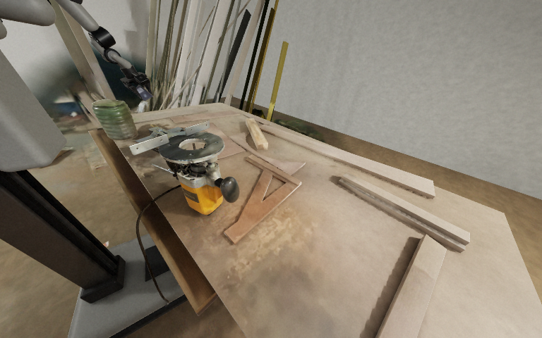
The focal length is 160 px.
For point column 80, row 188 and the thick wooden board at column 399, row 320, which is farther from the camera?
(A) point column 80, row 188
(B) the thick wooden board at column 399, row 320
Answer: A
Is the long wooden plank at column 362, row 162 less than 20 inches from the camera?
(A) Yes
(B) No
Answer: B
How far off is point column 303, row 337 from whoever took this picture?
(A) 5.5 inches
(B) 8.4 inches
(C) 12.8 inches
Answer: C
Which is at a greater distance from the camera, the grooved wooden beam at column 444, row 232 or the curved plywood offcut at column 297, row 165?
(A) the grooved wooden beam
(B) the curved plywood offcut
Answer: B
Estimate depth: point column 454, row 254.
(A) 27.9 inches
(B) 19.8 inches
Answer: B
